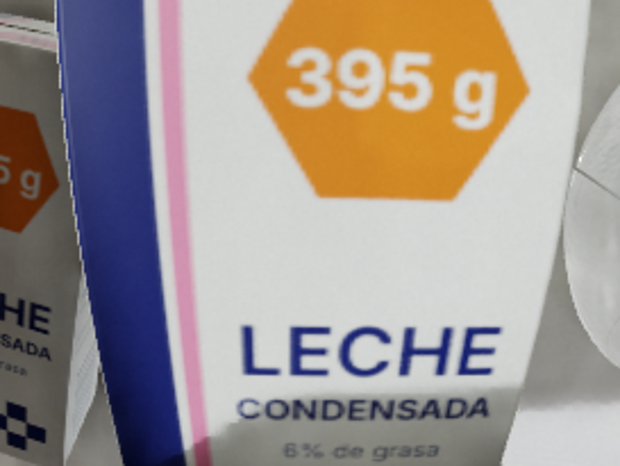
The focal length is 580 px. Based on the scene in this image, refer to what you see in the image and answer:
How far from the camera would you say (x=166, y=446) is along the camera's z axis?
8.1 centimetres

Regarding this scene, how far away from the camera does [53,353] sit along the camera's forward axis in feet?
0.42

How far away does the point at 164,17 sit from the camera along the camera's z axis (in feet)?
0.19

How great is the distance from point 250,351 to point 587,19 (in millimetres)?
59

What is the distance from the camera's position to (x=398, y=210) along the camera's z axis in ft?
0.22

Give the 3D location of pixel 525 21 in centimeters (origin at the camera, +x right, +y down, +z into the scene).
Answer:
(2.4, -2.4, 5.8)

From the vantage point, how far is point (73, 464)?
0.649ft

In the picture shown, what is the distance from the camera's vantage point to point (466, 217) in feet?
0.22

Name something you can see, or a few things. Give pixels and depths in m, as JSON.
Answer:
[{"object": "white blue carton", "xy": [337, 387], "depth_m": 0.076}]

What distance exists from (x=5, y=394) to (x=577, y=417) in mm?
192

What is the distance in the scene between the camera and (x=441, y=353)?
7.5cm

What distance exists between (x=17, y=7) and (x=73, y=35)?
98 millimetres

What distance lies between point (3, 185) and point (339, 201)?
8.3 cm

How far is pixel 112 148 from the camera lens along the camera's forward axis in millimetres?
63

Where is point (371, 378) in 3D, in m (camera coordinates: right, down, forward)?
(0.008, 0.020, 0.076)
